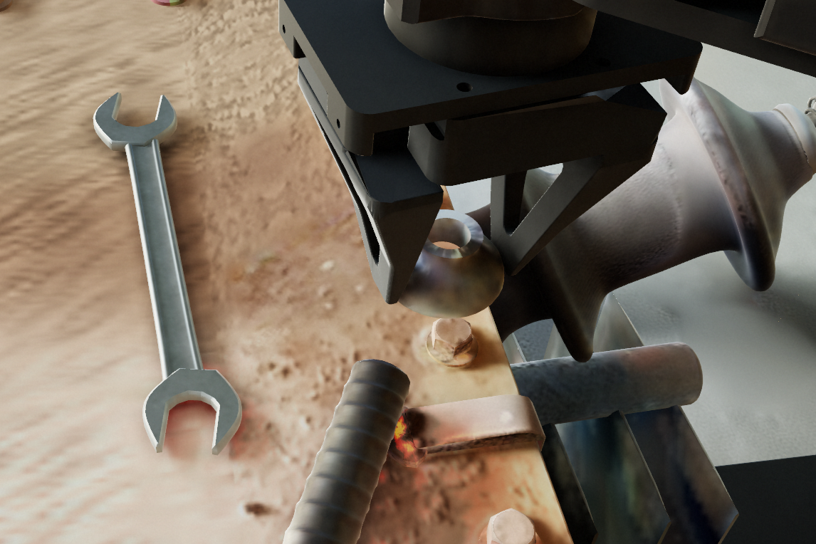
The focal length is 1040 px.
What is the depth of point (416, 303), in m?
0.344
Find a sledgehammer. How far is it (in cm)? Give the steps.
Location: (352, 488)
Edge pixels: (315, 460), (377, 484)
Size in the image = √((377 − 315)² + (484 − 460)²) = 66 px
Actual size ≈ 2.3 cm
Depth = focal length × actual size / size in the image = 1040 × 2.3 / 66 = 36.2 cm
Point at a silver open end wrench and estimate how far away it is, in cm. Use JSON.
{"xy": [176, 377], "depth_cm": 39.5}
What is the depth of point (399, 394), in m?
0.381
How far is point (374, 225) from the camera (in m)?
0.286
